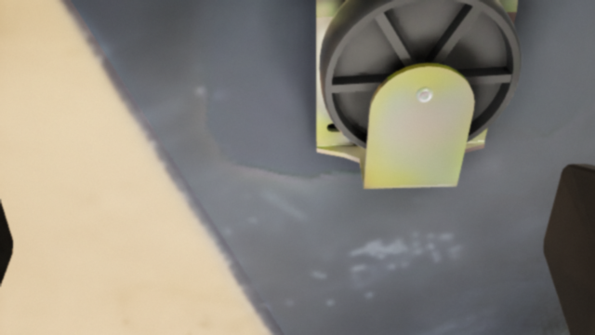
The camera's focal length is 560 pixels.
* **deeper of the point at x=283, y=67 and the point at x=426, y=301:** The point at x=426, y=301
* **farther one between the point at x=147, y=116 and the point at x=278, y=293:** The point at x=278, y=293
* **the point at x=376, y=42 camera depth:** 14 centimetres
